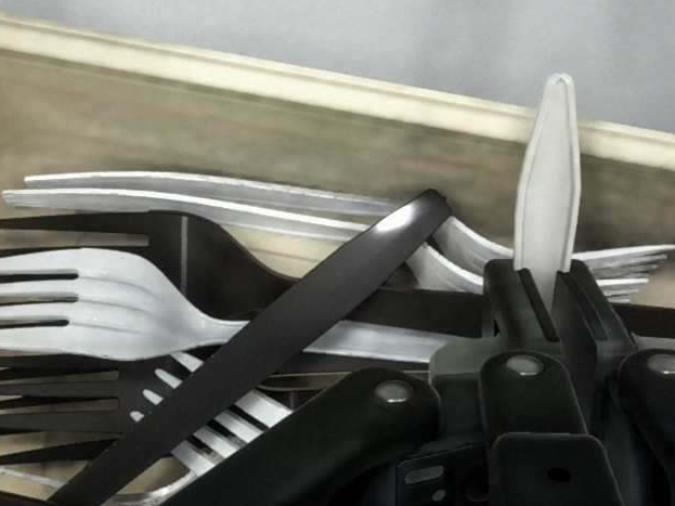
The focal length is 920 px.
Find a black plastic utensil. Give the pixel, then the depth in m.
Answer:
(83, 449), 0.219 m

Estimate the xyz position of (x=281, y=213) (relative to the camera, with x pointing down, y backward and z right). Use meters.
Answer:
(-0.009, -0.208, -0.013)

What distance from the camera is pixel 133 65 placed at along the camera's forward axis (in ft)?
0.54

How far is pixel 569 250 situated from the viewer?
6.14 inches

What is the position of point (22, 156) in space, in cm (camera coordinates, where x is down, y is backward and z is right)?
(-2.2, -21.3, -7.3)

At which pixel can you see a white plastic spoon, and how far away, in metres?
[542,245], 0.157 metres

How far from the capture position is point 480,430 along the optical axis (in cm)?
12.0

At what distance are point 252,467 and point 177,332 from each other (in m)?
0.10

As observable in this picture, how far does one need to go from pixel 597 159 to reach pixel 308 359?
0.254 feet

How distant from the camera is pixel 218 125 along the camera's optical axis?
7.38 inches

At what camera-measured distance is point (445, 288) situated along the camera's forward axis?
0.675 ft

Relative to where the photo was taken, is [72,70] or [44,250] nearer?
[72,70]

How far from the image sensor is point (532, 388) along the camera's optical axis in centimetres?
11.8

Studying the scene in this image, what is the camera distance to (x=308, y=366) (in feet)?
0.68

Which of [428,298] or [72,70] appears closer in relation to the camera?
[72,70]

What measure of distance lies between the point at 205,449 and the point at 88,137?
3.14 inches

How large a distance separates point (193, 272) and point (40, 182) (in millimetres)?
40

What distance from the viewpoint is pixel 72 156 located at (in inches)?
8.43
